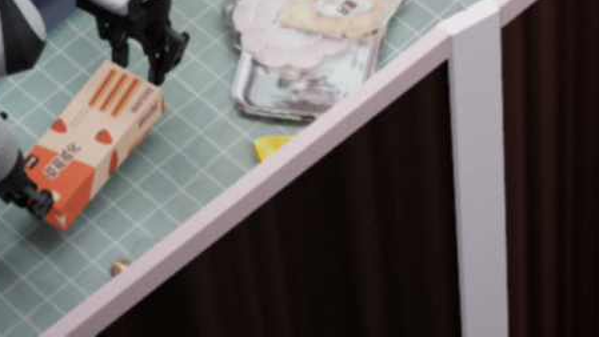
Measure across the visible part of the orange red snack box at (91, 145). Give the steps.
True span ≈ 9.7 cm
Opposite edges: (58, 117), (117, 166)
Span in pixels = √((117 − 58)² + (166 − 117)²) = 77 px
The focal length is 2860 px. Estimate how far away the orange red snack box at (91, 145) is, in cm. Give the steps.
Distance = focal length × true span / span in pixels = 2860 × 9.7 / 77 = 360.3 cm
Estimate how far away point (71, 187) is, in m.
3.54
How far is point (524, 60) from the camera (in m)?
2.62
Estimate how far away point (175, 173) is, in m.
3.66
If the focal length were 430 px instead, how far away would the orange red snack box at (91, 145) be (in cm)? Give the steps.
Distance = focal length × true span / span in pixels = 430 × 9.7 / 77 = 54.2 cm
